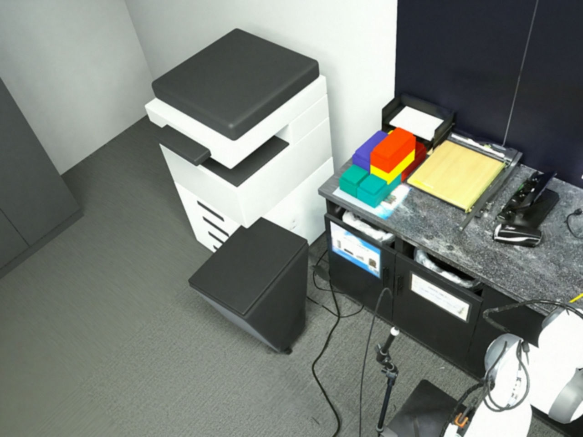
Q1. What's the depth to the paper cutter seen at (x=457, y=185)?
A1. About 2.26 m.

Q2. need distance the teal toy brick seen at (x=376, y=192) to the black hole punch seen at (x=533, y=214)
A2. About 0.62 m apart.

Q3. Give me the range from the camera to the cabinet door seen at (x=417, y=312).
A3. Estimated at 2.55 m.

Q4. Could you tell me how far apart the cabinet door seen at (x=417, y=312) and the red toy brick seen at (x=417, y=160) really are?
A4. The distance is about 0.71 m.

